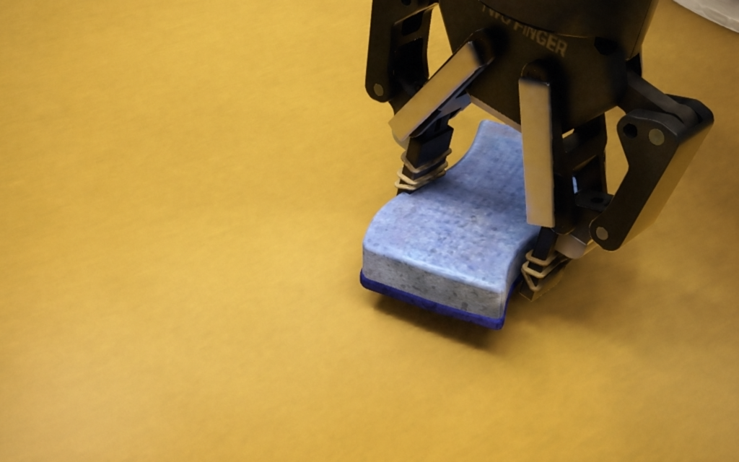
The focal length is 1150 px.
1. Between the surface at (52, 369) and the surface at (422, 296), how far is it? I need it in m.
Estimated: 0.148 metres.
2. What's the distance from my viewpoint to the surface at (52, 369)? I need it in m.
Around 0.448 metres.
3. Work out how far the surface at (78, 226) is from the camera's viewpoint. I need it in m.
0.514 metres.
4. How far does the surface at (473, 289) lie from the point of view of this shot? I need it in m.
Maybe 0.443 metres.
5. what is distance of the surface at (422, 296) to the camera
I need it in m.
About 0.460 metres.
